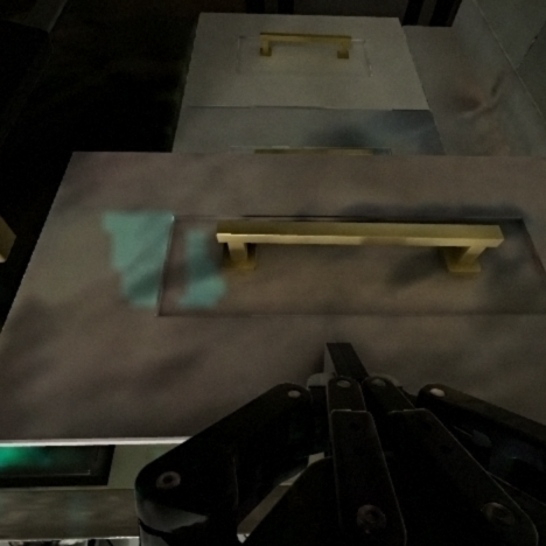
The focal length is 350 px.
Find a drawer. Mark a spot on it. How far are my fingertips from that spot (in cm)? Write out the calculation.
Where the fingertips would meet: at (336, 361), depth ≈ 16.8 cm
Drawer: at (254, 47), depth ≈ 59.9 cm
Ahead = object depth − fingertip depth = 59.9 − 16.8 = 43.1 cm
Right of the fingertips ≈ -7.9 cm
Down from the fingertips ≈ -44.0 cm
Distance = √(ahead² + right² + down²) = √(43.1² + (-7.9)² + (-44.0)²) = 62.1 cm
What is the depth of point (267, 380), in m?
0.168
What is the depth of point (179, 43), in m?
0.604
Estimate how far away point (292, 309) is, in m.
0.190
